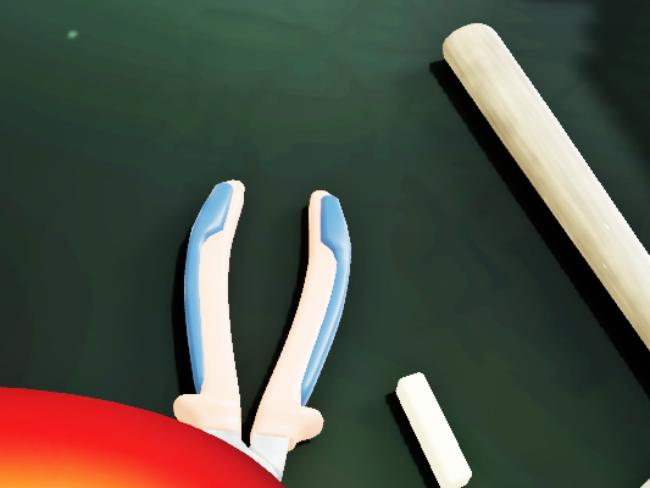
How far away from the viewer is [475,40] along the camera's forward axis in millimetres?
397

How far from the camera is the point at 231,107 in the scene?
1.277ft

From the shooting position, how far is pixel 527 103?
1.240 feet

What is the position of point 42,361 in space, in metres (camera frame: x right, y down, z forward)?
(-0.098, 0.041, 0.314)

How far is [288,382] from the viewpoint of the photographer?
0.991 feet

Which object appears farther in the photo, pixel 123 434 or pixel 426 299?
pixel 426 299

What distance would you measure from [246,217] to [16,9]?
15.6 cm

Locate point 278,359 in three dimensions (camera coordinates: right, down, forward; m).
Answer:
(-0.016, 0.041, 0.324)

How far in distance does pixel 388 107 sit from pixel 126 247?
131 millimetres

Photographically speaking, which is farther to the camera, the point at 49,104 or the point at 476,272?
the point at 49,104

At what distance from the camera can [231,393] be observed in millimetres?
297

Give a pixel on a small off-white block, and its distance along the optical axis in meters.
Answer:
(426, 411), 0.306 meters

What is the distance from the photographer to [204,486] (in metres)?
0.24

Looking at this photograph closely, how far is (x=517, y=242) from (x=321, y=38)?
0.13m

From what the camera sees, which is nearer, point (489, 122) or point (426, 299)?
point (426, 299)

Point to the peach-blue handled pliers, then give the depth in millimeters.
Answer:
(320,303), 322 millimeters

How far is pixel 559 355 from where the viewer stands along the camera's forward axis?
1.101 feet

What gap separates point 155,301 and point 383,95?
0.14 metres

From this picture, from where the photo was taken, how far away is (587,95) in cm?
41.4
